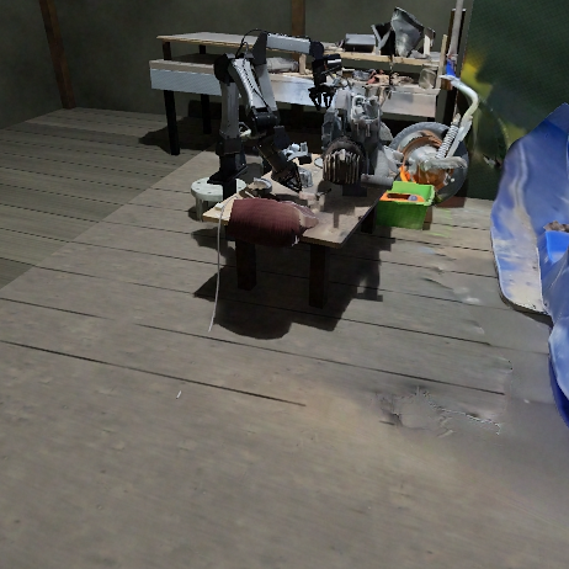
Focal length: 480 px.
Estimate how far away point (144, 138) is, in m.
3.119
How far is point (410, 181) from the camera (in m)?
2.260
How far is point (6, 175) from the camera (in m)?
2.533
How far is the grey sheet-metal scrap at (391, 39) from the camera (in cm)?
222.4
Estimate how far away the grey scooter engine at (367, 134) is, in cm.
156.1
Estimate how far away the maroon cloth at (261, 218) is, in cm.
139.1
